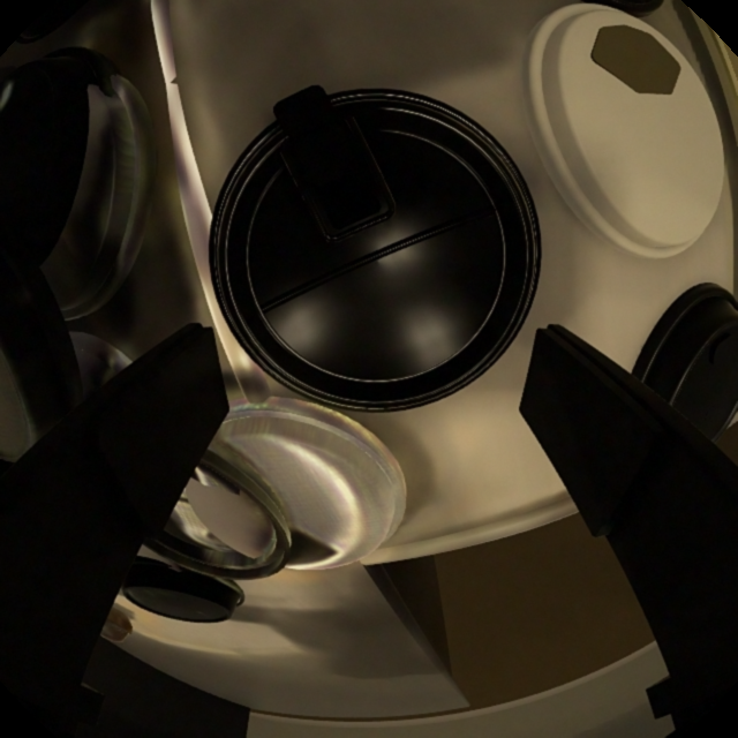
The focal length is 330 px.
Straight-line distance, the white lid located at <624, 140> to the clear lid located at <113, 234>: 14.3 centimetres.
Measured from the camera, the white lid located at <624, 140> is 5.5 centimetres away.
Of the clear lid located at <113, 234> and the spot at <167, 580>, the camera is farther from the spot at <167, 580>.
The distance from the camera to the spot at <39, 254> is 6.2 centimetres.
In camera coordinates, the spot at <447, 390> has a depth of 8.6 centimetres.
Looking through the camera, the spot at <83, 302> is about 8.1 centimetres away.
